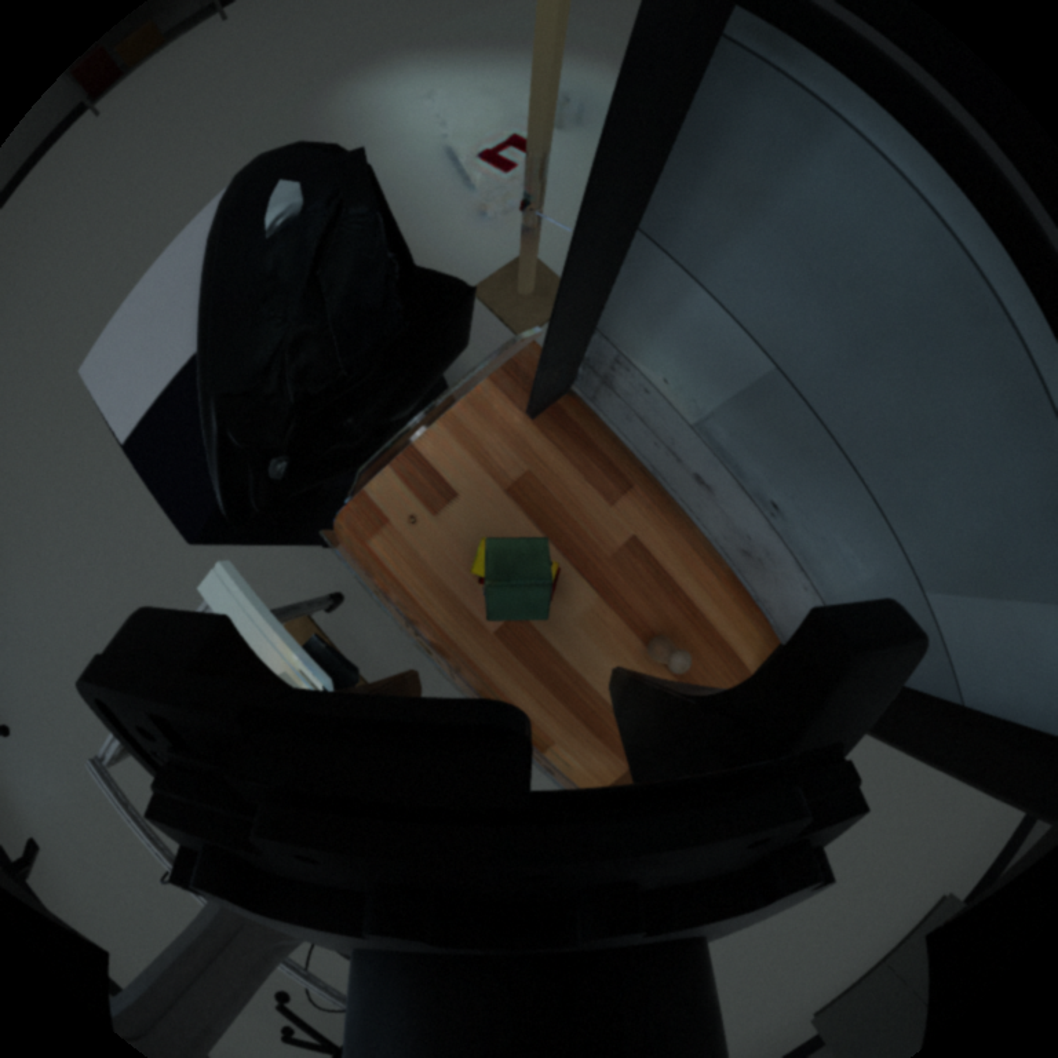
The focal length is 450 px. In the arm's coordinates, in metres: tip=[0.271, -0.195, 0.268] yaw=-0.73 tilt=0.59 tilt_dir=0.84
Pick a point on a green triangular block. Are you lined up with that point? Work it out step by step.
Green triangular block: at (531, 571)
Going straight down, the gripper lands at: (512, 602)
Error right in the picture ≈ 0.008 m
Error up in the picture ≈ 0.038 m
Picture right, in the arm's axes = (cos(yaw), sin(yaw)) = (cos(-0.73), sin(-0.73)) = (0.745, -0.667)
Picture up, in the arm's axes = (-sin(yaw), cos(yaw)) = (0.667, 0.745)
Move = error right × picture right + error up × picture up = 0.008 × (0.745, -0.667) + 0.038 × (0.667, 0.745) = (0.031, 0.023) m
Target = tip + move = (0.271, -0.195) + (0.031, 0.023) = (0.302, -0.172) m
Distance to move = √(0.031² + 0.023²) = 0.039 m
Lined up (within 0.02 m)? 0.039 ≥ 0.02, so no
